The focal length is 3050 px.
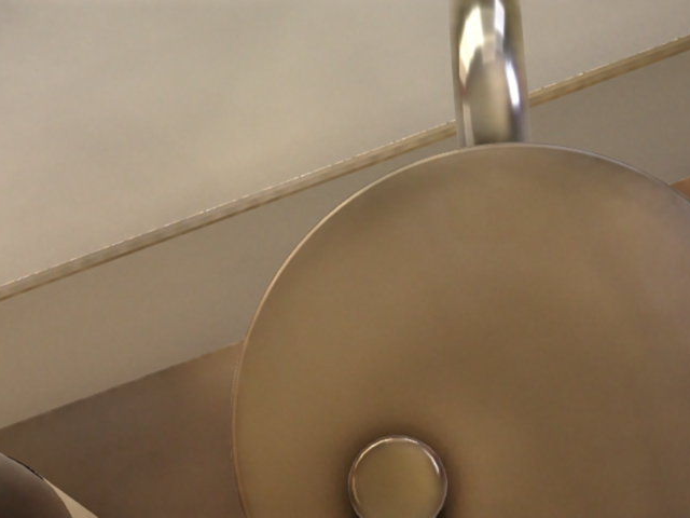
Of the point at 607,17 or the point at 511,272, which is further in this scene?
the point at 607,17

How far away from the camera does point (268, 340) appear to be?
0.559 meters

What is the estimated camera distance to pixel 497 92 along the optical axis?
594mm

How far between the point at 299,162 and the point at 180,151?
30mm

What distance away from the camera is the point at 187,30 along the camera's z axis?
77.0 cm

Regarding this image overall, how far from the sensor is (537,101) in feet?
2.323

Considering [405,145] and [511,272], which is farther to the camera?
[405,145]

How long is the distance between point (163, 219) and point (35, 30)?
0.196 ft

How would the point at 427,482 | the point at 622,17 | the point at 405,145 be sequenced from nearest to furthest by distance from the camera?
the point at 427,482 → the point at 405,145 → the point at 622,17

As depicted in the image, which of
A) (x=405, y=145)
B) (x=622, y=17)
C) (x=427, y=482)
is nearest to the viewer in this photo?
(x=427, y=482)

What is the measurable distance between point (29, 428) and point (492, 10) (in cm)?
20.0

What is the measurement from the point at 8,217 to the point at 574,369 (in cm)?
25.1

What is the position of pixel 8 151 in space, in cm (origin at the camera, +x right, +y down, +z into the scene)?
(-8.5, -2.7, 76.7)

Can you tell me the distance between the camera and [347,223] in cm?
56.2

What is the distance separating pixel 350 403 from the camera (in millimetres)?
552

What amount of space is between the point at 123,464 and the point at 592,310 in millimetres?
222

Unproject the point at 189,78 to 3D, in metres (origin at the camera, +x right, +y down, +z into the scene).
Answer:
(-0.039, -0.046, 0.768)

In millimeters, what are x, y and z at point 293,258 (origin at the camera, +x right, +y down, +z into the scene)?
(-9, 0, 563)

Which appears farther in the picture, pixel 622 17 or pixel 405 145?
pixel 622 17

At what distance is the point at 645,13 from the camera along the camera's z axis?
763 millimetres

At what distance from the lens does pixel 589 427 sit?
547 mm

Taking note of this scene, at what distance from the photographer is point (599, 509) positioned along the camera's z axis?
0.545 m

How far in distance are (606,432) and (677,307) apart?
0.027 m
